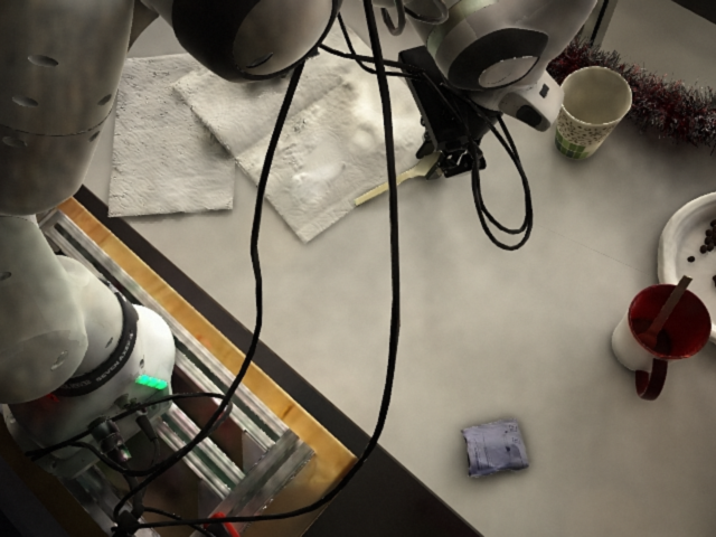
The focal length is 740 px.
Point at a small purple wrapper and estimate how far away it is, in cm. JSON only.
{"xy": [493, 453], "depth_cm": 90.1}
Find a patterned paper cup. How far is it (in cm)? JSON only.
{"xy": [610, 94], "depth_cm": 98.1}
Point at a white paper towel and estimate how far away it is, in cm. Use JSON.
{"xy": [150, 143], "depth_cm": 113.0}
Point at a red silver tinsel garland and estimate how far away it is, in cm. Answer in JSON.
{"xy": [642, 95], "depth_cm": 102.3}
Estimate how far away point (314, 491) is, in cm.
89.1
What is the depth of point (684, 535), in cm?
85.9
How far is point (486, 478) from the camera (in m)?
0.91
